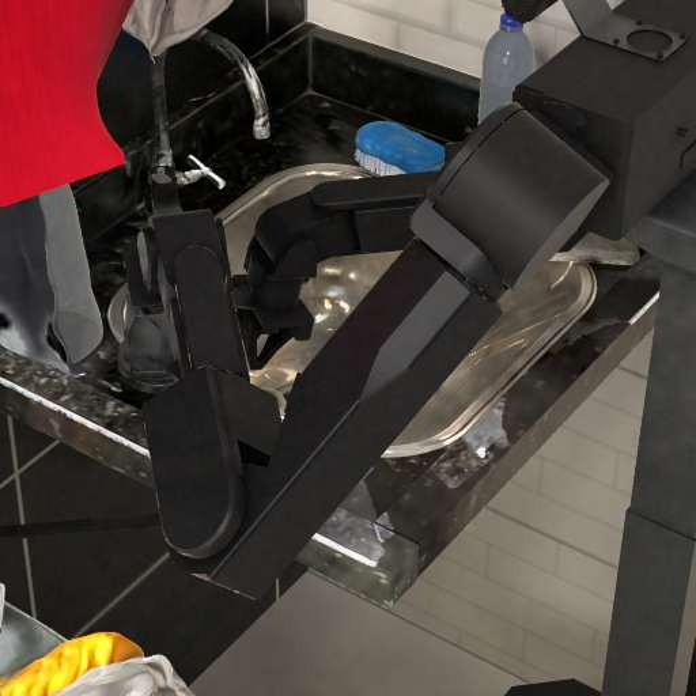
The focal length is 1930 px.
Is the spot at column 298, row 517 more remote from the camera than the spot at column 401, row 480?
No
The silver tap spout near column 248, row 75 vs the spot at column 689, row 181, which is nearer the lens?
spot at column 689, row 181
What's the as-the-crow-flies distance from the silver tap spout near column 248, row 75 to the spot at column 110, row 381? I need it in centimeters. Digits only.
36
